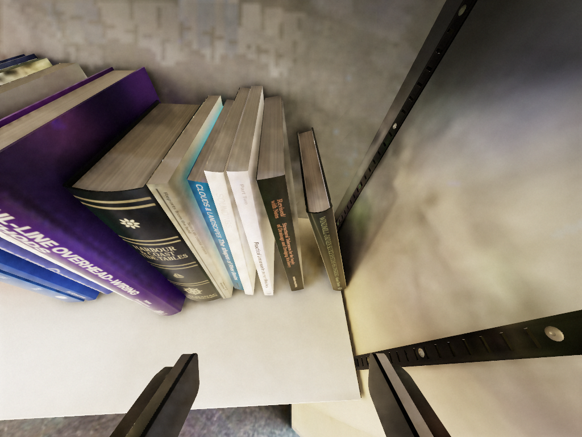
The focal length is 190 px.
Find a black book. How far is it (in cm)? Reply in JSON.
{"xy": [331, 259], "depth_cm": 24.4}
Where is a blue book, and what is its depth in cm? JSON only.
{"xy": [18, 280], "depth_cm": 21.0}
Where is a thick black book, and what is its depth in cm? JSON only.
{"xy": [137, 223], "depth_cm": 15.1}
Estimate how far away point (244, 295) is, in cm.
31.4
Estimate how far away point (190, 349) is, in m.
0.261
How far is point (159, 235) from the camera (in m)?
0.166
